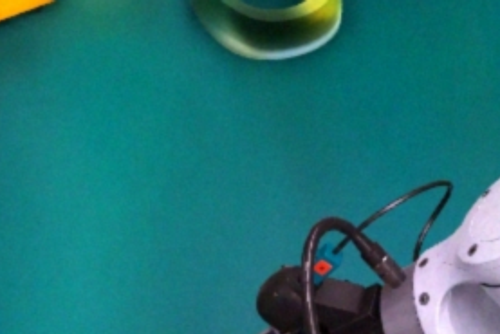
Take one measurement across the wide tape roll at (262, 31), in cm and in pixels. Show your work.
True size ≈ 9.8 cm
Opposite edges: (206, 29), (337, 29)
Size in the image = 337 - 206 = 131 px
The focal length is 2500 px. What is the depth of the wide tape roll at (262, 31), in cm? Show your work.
Distance = focal length · true size / size in the image = 2500 · 9.8 / 131 = 187.0 cm
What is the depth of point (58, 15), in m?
1.882
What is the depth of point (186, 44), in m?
1.877
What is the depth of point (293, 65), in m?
1.873
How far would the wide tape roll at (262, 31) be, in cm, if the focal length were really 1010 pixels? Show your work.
Distance = focal length · true size / size in the image = 1010 · 9.8 / 131 = 75.6 cm
